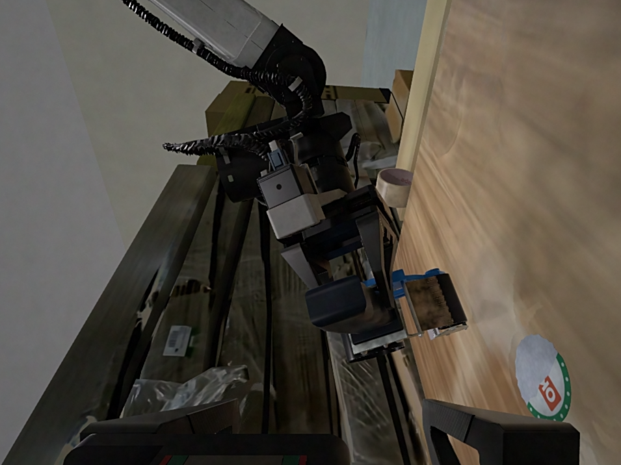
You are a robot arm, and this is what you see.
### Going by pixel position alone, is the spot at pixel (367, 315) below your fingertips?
no

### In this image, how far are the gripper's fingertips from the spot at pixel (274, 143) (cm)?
18.4

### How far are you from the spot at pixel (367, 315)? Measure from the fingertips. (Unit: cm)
10.3

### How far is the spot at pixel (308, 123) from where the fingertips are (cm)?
28.1

